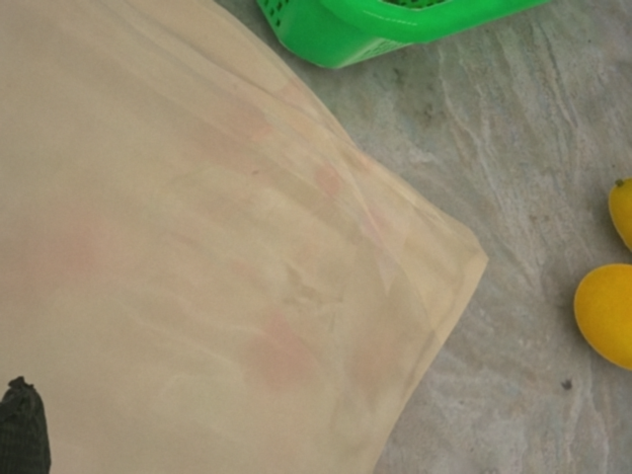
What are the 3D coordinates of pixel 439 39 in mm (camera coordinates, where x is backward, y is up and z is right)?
(-482, 146, 92)

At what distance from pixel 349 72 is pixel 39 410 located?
0.376 m

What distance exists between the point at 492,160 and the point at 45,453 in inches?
16.41

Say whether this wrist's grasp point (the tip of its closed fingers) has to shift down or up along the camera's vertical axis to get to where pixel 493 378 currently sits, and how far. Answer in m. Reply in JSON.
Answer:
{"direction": "down", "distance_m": 0.061}

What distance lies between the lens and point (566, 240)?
473mm

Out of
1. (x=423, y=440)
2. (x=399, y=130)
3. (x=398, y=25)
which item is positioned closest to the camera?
(x=398, y=25)

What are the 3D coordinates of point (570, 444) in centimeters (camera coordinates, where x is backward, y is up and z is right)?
(-41.8, -13.4, 16.4)

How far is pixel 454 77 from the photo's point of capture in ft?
1.564

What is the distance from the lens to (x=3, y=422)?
0.081m

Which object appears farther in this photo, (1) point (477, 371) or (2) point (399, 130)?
(2) point (399, 130)

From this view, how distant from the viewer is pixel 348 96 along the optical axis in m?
0.431

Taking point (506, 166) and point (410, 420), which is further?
point (506, 166)

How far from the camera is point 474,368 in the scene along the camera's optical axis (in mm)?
406

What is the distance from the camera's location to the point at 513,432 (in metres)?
0.403

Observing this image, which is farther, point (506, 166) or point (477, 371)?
point (506, 166)

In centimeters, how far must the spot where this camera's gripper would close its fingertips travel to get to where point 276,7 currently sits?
34.1

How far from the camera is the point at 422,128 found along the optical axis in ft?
1.472

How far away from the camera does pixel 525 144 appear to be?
1.595 ft

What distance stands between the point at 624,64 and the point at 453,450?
38.2 cm

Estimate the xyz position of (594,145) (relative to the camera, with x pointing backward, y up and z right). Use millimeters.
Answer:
(-518, 73, 222)

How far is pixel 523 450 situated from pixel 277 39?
0.994ft

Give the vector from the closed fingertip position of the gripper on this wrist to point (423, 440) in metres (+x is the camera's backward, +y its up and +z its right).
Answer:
(-0.282, -0.090, 0.056)

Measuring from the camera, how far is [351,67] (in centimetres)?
43.9

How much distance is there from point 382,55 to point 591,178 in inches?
7.56

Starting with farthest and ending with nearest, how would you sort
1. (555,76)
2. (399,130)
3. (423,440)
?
(555,76), (399,130), (423,440)

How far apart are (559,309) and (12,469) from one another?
422 mm

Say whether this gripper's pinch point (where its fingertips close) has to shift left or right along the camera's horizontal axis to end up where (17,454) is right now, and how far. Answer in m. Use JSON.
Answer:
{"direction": "left", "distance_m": 0.045}
